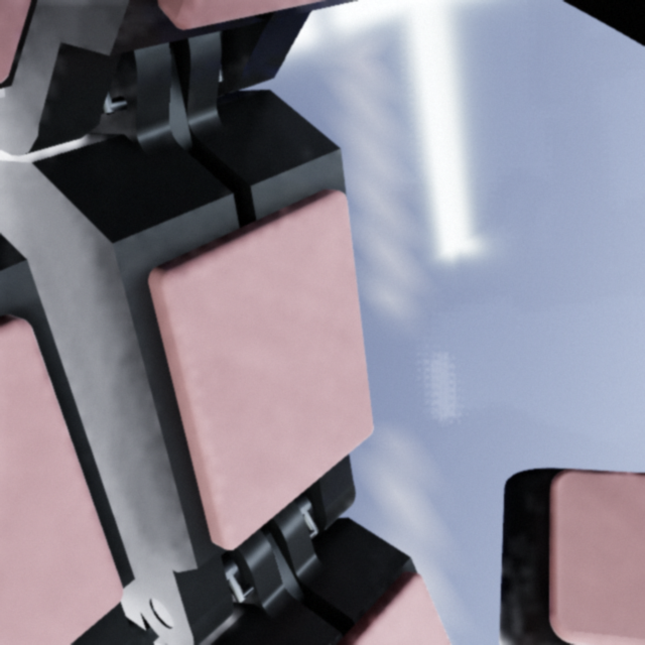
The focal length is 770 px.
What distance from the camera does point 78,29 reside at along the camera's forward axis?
51 millimetres

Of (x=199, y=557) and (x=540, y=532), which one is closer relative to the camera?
(x=199, y=557)

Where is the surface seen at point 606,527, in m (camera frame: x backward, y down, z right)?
(-0.098, 0.026, 0.036)

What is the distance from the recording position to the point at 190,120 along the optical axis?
0.232ft

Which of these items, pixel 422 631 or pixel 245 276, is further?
pixel 422 631

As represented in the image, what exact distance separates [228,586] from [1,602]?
30 mm

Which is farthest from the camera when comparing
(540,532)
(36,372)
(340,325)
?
(540,532)

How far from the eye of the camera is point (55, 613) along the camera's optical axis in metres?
0.064

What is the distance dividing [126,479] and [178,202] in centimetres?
2.9

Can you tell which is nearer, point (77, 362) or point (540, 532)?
point (77, 362)

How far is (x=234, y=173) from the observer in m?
0.069

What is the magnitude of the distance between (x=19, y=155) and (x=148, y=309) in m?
0.016

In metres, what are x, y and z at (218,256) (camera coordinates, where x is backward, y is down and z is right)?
(-0.064, -0.006, -0.009)

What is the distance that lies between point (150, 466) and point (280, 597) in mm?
29

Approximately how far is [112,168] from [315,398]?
30mm

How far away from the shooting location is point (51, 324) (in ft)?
0.236

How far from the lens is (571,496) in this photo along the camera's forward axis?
101 millimetres

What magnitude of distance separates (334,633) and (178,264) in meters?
0.048

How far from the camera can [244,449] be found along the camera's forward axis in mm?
71

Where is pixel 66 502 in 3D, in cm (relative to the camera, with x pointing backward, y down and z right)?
(-6.2, 1.5, -2.1)

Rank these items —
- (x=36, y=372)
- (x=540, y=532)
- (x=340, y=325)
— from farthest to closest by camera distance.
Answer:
1. (x=540, y=532)
2. (x=340, y=325)
3. (x=36, y=372)

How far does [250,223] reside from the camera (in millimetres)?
70

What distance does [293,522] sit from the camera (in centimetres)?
9.2
